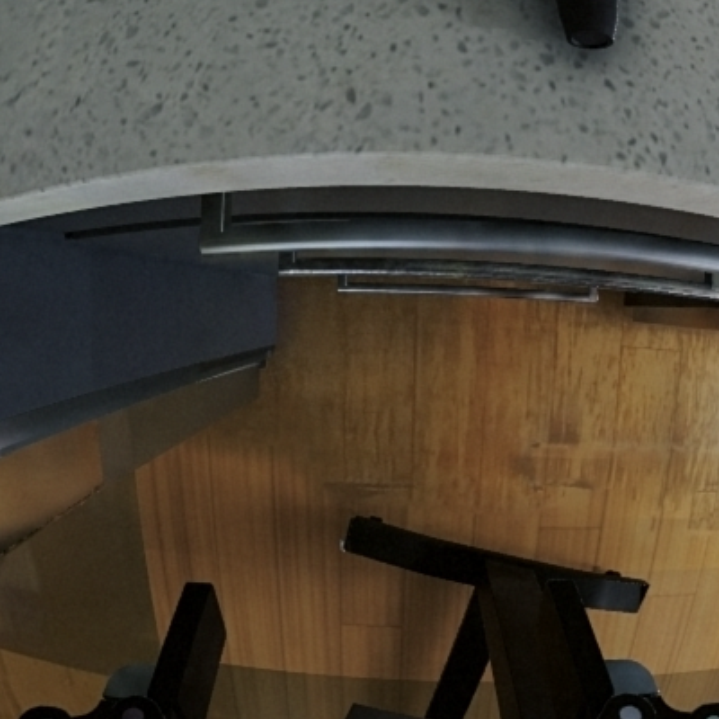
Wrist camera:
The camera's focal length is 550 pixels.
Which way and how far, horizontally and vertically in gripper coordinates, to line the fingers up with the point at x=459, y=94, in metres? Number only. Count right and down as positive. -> [0.02, -0.13]
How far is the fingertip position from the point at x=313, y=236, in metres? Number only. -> 0.14
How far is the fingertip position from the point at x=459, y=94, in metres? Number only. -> 0.14
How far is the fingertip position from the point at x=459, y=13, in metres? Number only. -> 0.17
